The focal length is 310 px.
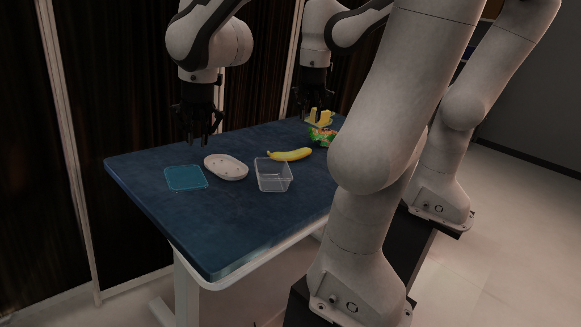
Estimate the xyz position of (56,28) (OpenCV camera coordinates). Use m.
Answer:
(-0.629, -0.362, 0.846)

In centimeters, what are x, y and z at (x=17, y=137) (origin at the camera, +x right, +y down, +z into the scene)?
(-76.5, -7.4, 88.2)

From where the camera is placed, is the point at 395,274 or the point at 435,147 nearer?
the point at 395,274

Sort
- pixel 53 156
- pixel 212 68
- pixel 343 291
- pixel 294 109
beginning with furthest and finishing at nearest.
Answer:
pixel 294 109, pixel 53 156, pixel 212 68, pixel 343 291

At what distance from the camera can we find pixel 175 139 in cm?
121.2

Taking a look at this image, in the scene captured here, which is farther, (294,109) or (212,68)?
(294,109)

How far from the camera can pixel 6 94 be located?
2.708 feet

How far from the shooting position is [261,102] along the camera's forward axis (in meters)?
1.505

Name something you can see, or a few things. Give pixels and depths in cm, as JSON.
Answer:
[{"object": "yellow banana", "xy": [302, 153], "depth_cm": 117.2}, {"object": "white oval tray", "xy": [215, 164], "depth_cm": 106.2}, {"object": "clear plastic container", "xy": [280, 180], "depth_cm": 93.5}]

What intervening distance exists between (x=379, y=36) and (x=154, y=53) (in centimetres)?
125.2

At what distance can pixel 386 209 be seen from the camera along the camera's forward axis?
53.3 centimetres

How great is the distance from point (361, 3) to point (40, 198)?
5.246 ft

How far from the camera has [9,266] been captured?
102.4cm

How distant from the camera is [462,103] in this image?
0.762 metres

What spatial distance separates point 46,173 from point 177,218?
1.672 feet

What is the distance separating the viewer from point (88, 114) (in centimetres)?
98.7

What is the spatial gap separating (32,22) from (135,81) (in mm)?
291

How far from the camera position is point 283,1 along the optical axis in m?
1.364
